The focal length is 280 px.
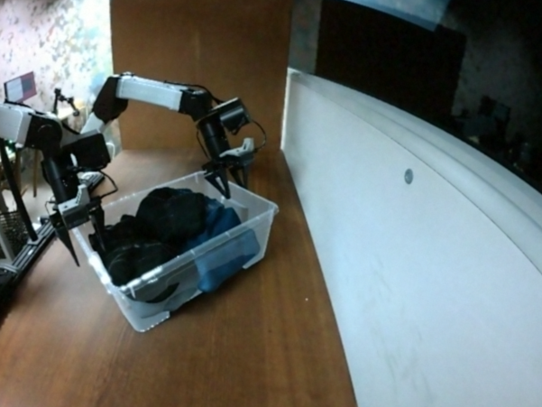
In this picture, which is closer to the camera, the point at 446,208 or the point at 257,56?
the point at 446,208

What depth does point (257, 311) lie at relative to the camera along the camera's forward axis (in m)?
0.522

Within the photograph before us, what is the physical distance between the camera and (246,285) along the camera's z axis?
582mm

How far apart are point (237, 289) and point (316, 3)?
3.233 feet

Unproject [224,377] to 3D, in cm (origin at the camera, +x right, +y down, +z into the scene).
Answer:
(-7.2, 28.0, 39.1)

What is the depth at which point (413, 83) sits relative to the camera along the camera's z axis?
0.362 m

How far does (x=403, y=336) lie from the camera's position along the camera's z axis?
0.930ft

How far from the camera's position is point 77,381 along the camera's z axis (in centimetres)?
32.5

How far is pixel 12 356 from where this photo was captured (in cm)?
31.7

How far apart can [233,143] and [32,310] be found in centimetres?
109.6

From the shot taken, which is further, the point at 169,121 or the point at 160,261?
the point at 169,121

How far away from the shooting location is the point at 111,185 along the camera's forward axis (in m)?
0.937

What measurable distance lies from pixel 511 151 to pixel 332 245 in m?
0.423

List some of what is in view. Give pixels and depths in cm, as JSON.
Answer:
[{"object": "folded blue jeans", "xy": [229, 267], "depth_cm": 56.4}, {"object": "folded black garment", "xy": [188, 215], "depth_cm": 55.3}]

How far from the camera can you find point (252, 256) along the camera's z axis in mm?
624

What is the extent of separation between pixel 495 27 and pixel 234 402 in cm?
58.7

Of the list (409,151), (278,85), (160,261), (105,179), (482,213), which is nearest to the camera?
(482,213)

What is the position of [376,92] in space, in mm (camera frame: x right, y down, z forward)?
(202, -212, 487)
